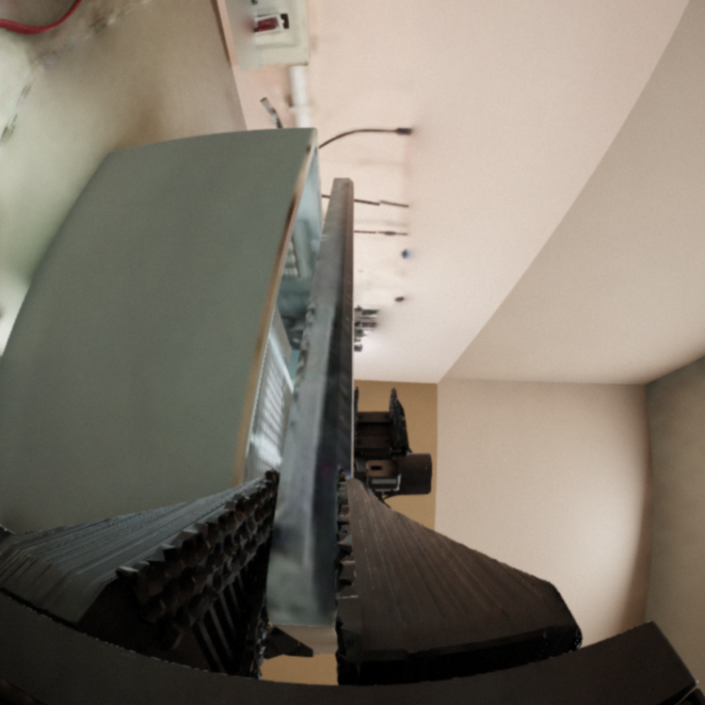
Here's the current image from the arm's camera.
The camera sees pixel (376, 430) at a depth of 0.523 metres.
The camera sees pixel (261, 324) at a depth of 0.144 metres.
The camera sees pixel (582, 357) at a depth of 1.446 metres.
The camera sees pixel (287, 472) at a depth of 0.090 metres.
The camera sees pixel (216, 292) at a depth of 0.151 metres.
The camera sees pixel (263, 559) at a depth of 0.075 metres.
